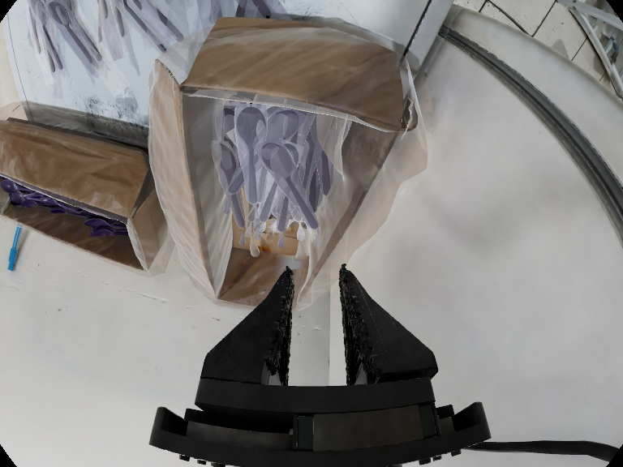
> Determine if the end effector, advanced 360 mm along its pointing direction, would still be short of the wrapped spoon @ x=287, y=179.
Nope.
> With 410 mm more along my pointing direction, would I still be short of the sleeved spoon @ x=86, y=55?
Nope.
> Distance from the end of the fingers to the white refrigerator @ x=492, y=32, please. Use mm.
That's about 292 mm.
> Give the straight-line distance between the spot at x=507, y=36 and the tool tip. Use mm.
Estimated at 280 mm.
> Tell me whether the sleeved spoon @ x=86, y=55 is left or right of the end effector.
Should be left.
> Lateral offset direction of the wrapped spoon @ x=287, y=179 relative to the TCP: left or right?
The answer is left.
